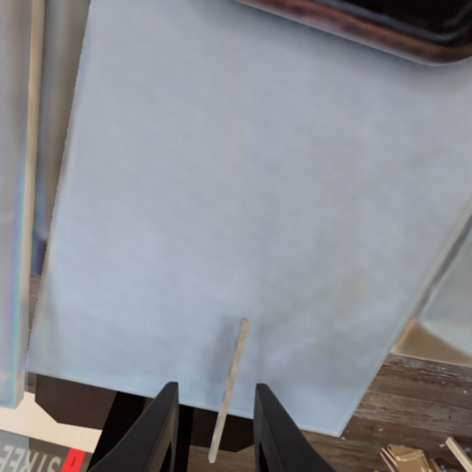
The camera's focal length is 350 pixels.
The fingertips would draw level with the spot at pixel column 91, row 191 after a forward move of 0.01 metres.
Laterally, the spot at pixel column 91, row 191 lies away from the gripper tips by 0.03 metres left.
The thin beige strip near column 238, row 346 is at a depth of 0.11 metres.
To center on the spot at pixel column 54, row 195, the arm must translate left.
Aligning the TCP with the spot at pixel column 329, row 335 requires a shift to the right.
